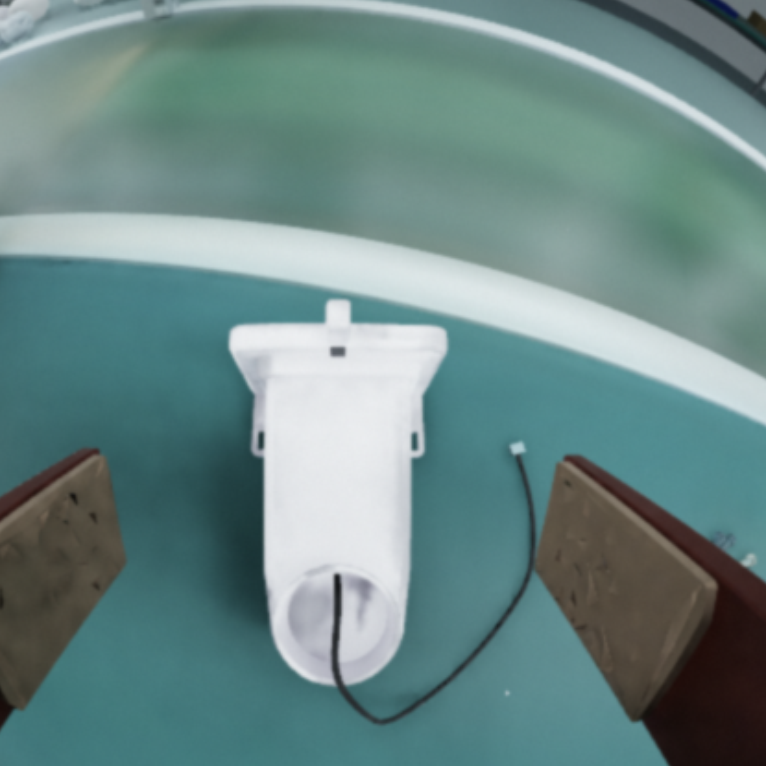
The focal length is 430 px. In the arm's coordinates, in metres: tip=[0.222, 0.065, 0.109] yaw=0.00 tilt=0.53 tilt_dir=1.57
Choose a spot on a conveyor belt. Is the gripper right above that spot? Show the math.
Conveyor belt: pixel (512, 148)
Where the gripper would land: (334, 531)
Error right in the picture ≈ 0.143 m
Error up in the picture ≈ 0.300 m
Picture right, in the arm's axes = (cos(yaw), sin(yaw)) = (cos(0.00), sin(0.00)) = (1.000, 0.000)
Picture up, in the arm's axes = (-sin(yaw), cos(yaw)) = (0.000, 1.000)
Move = error right * picture right + error up * picture up = 0.143 * (1.000, 0.000) + 0.300 * (0.000, 1.000) = (0.143, 0.300) m
New position = tip + move = (0.222, 0.065) + (0.143, 0.300) = (0.365, 0.365) m
Distance to move = sqrt(0.143^2 + 0.300^2) = 0.332 m
Lined up (within 0.02 m)? 0.332 >= 0.02, so no
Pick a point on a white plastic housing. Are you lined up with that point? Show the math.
White plastic housing: pixel (373, 386)
Where the gripper would land: (334, 531)
Error right in the picture ≈ 0.016 m
Error up in the picture ≈ 0.059 m
Picture right, in the arm's axes = (cos(yaw), sin(yaw)) = (cos(0.00), sin(0.00)) = (1.000, 0.000)
Picture up, in the arm's axes = (-sin(yaw), cos(yaw)) = (0.000, 1.000)
Move = error right * picture right + error up * picture up = 0.016 * (1.000, 0.000) + 0.059 * (0.000, 1.000) = (0.016, 0.059) m
New position = tip + move = (0.222, 0.065) + (0.016, 0.059) = (0.238, 0.124) m
Distance to move = sqrt(0.016^2 + 0.059^2) = 0.061 m
Lined up (within 0.02 m)? 0.061 >= 0.02, so no
